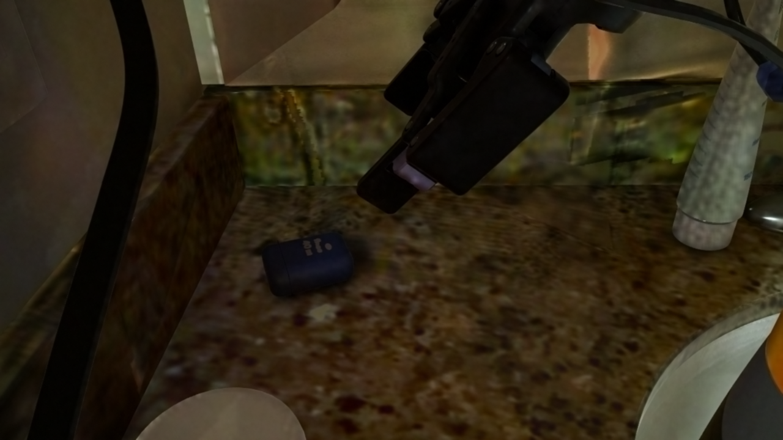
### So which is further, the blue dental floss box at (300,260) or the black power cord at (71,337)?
the blue dental floss box

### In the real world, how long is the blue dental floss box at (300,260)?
roughly 0.052 metres

